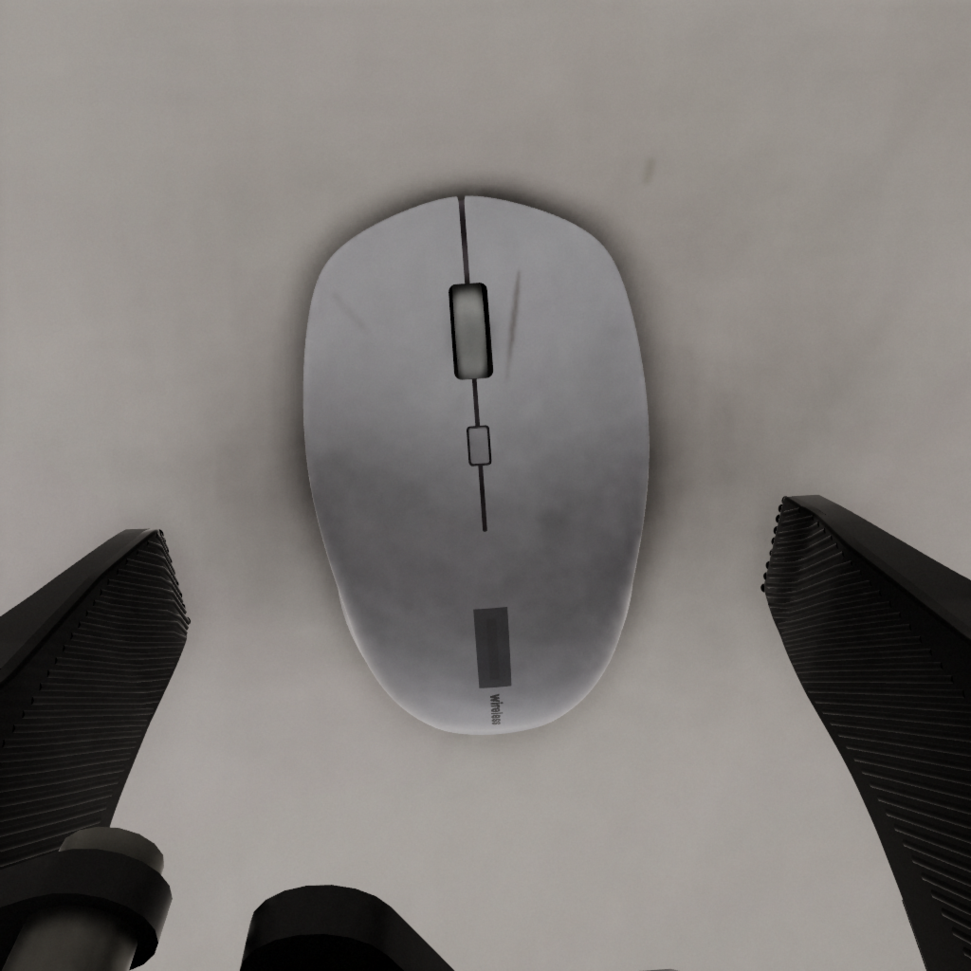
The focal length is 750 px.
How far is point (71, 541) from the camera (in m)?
0.155
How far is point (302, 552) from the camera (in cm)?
15.7
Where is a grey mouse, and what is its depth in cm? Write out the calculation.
Pixel: (483, 359)
Edges: (459, 201), (500, 733)
Apparent size = sqrt((500 - 459)^2 + (733 - 201)^2) = 534 px
True size: about 9.5 cm
Depth = focal length * true size / apparent size = 750 * 9.5 / 534 = 13.3 cm
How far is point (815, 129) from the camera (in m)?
0.139
